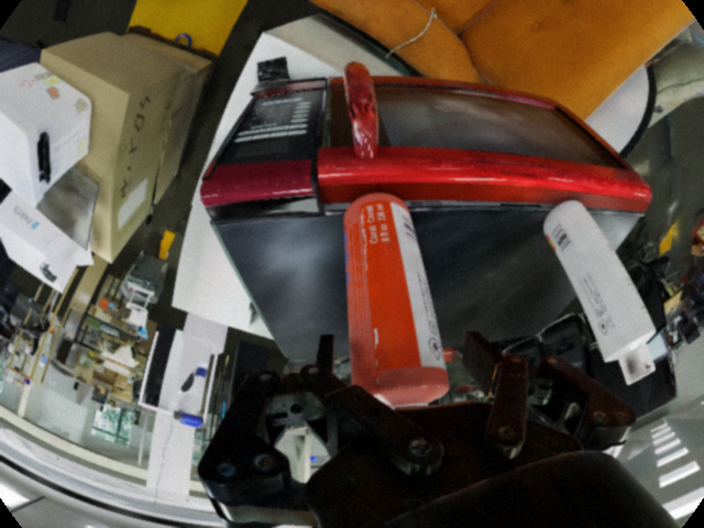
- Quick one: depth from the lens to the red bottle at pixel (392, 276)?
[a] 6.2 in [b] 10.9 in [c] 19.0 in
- [a]
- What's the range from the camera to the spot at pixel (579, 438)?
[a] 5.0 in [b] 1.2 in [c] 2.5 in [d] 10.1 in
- [c]
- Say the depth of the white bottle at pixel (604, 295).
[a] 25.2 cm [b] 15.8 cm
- [b]
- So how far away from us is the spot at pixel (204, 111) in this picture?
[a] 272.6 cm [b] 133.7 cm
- [b]
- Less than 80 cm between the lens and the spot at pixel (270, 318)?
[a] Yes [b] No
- [a]
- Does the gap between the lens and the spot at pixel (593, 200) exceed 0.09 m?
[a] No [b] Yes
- [b]
